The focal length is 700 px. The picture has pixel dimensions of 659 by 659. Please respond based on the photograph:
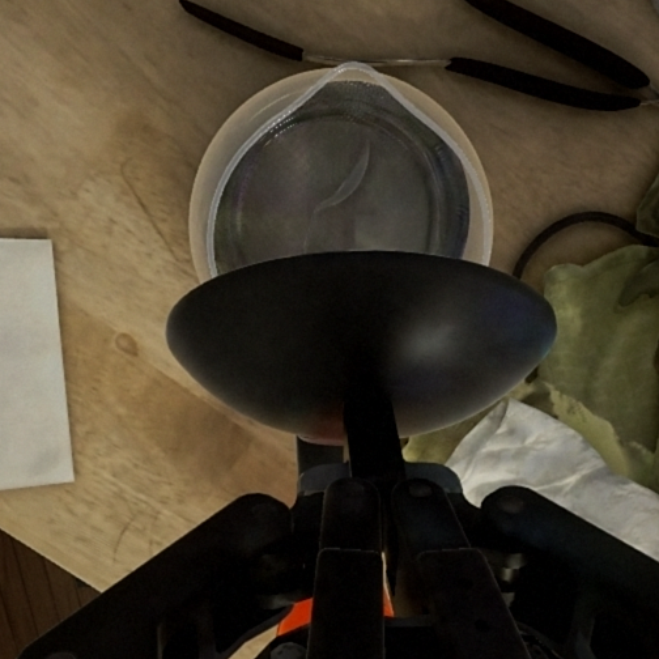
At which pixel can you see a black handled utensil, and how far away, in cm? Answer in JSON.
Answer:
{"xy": [575, 47], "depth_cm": 40.6}

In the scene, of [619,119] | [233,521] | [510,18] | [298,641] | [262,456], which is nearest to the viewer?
[298,641]

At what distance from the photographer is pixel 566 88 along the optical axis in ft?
1.345

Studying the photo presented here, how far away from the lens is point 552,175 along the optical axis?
0.443 meters

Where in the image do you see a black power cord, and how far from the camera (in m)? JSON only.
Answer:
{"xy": [543, 237], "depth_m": 0.446}

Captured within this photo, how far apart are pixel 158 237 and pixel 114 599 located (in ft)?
1.151

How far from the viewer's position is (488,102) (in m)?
0.432

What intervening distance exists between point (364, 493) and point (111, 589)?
0.053m

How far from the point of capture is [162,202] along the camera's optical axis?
1.442 ft

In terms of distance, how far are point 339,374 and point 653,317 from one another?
329 millimetres

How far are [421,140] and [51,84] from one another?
0.739ft

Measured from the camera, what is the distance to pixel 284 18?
418mm

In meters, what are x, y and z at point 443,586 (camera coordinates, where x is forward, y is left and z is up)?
(0.116, -0.019, -0.043)

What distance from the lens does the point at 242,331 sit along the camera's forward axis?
0.176 metres

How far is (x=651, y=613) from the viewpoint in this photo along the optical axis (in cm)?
11.8

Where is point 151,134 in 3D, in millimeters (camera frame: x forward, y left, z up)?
(430, 110, 120)

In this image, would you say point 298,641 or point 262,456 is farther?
point 262,456

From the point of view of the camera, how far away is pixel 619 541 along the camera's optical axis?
133 mm

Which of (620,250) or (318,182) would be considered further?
(620,250)
